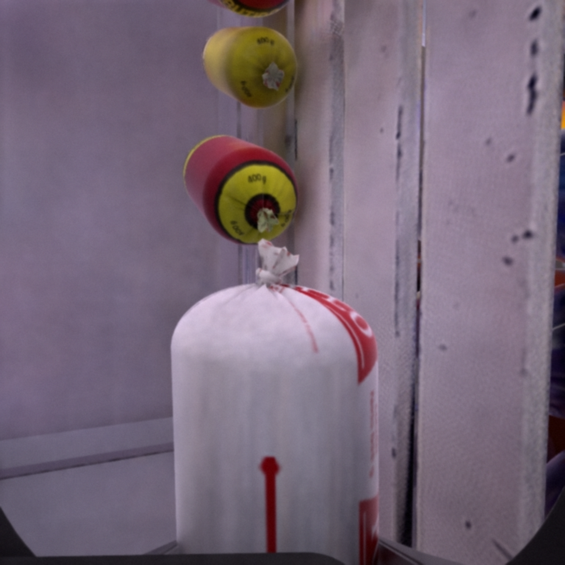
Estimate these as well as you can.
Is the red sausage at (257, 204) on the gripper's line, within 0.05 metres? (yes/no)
No.
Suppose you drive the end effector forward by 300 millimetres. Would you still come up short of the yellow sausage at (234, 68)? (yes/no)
No.
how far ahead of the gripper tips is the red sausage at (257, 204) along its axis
5.7 inches.
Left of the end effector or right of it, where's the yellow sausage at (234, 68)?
Left.
